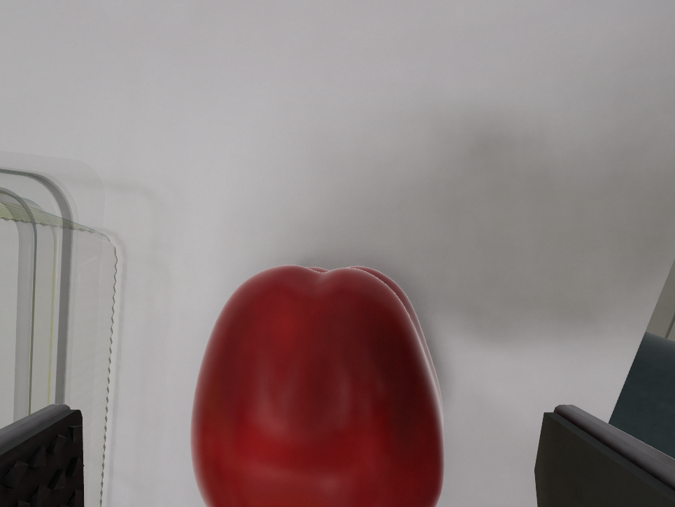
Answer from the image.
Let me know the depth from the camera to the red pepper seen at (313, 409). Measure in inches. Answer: roughly 3.4 in
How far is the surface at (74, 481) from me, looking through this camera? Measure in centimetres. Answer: roughly 6.0 cm
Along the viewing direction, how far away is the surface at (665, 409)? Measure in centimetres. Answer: roughly 23.5 cm
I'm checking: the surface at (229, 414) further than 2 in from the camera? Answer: yes
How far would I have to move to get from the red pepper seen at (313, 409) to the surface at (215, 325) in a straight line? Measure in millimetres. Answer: roughly 40 mm
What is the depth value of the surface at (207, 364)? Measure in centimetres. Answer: roughly 10.0 cm
